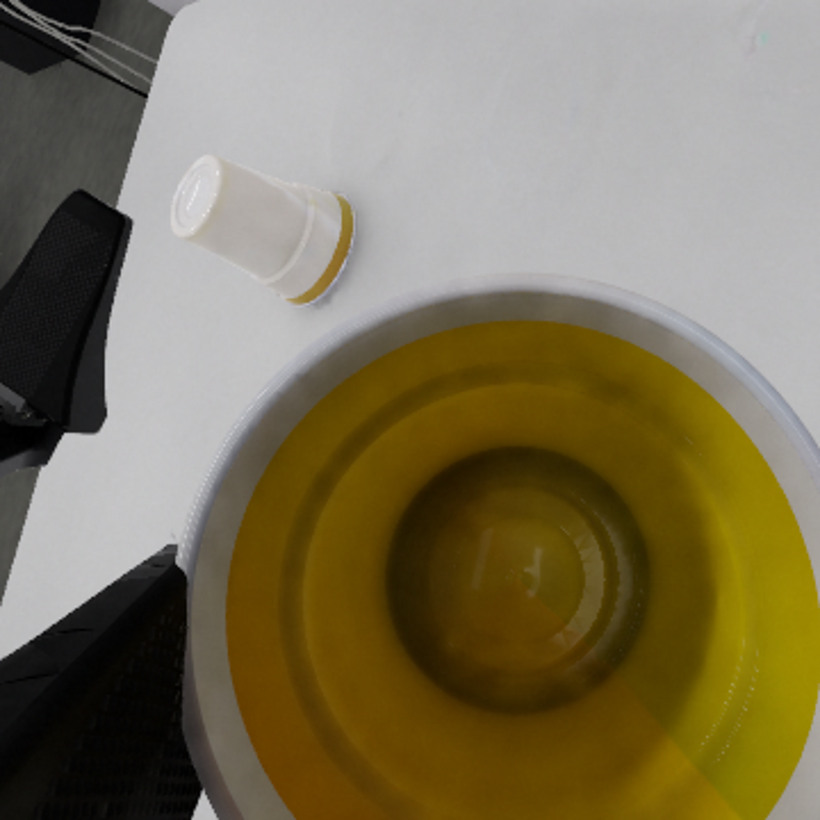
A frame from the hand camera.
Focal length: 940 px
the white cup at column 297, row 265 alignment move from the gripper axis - 12 centimetres left, then 6 centimetres down
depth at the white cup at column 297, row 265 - 52 centimetres
